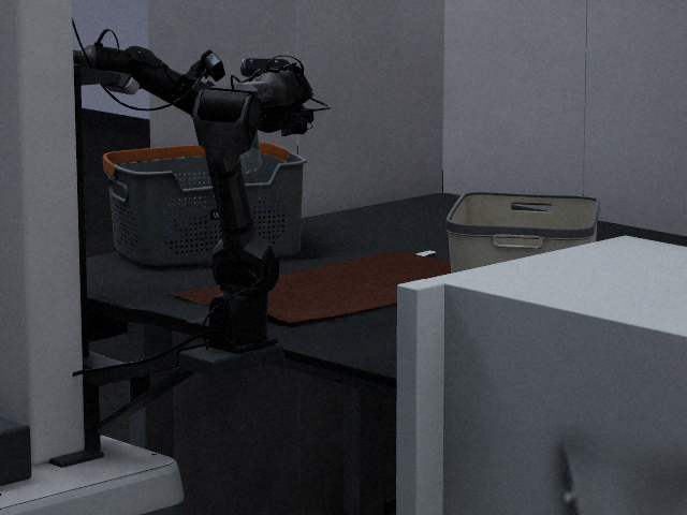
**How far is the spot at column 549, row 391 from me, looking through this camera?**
About 3.12m.

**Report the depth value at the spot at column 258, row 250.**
About 3.91m.

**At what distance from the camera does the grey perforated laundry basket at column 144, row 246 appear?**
About 4.70m.

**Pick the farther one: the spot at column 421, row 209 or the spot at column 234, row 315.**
The spot at column 421, row 209.

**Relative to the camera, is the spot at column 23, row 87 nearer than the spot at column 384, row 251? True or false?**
True.

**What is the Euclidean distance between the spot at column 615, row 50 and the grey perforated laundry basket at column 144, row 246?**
About 1.13m.

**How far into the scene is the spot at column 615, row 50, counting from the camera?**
About 5.13m.

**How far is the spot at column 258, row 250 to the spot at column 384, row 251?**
About 1.00m.

